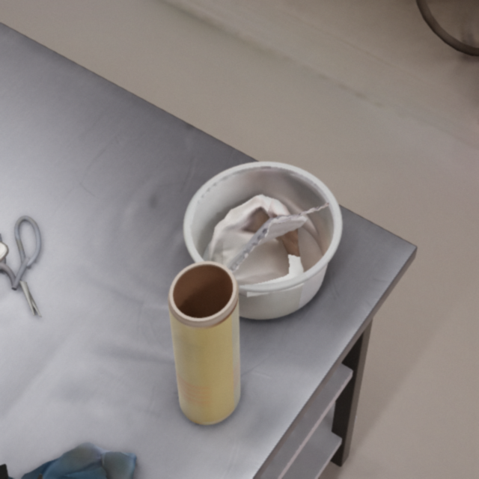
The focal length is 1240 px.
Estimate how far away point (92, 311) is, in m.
1.93
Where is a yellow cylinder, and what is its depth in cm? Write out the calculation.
Location: (213, 298)
Edges: (172, 343), (239, 342)
Size in pixels = sqrt((239 - 172)^2 + (343 - 342)^2) = 67 px
Real size ≈ 9.4 cm
Depth = focal length * real size / size in pixels = 1240 * 9.4 / 67 = 174.0 cm
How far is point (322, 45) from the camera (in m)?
3.34
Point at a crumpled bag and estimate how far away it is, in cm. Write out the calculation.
Location: (243, 241)
Edges: (214, 227), (300, 254)
Size in pixels = sqrt((300 - 214)^2 + (254 - 227)^2) = 90 px
Real size ≈ 13.7 cm
Depth = focal length * real size / size in pixels = 1240 * 13.7 / 90 = 188.8 cm
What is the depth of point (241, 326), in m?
1.92
